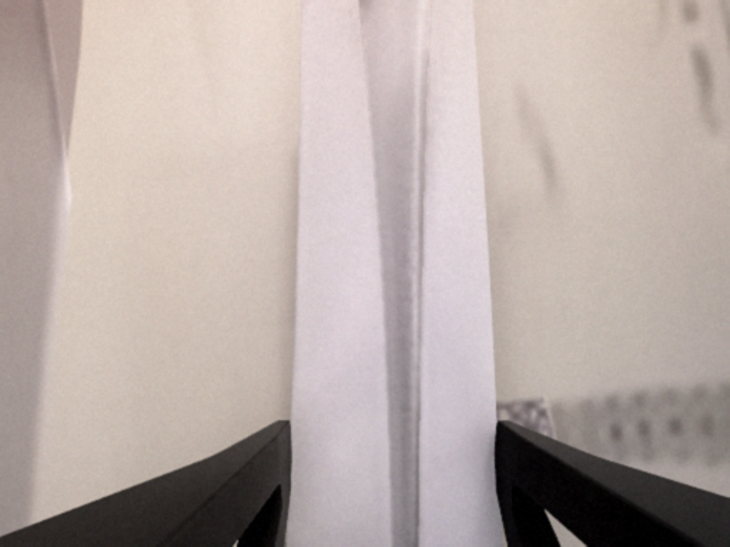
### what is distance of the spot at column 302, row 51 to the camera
14 cm

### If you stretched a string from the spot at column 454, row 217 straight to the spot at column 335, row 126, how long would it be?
4 cm

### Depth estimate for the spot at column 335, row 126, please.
13 cm

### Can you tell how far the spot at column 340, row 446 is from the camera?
12 cm

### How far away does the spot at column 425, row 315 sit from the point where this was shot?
12 cm

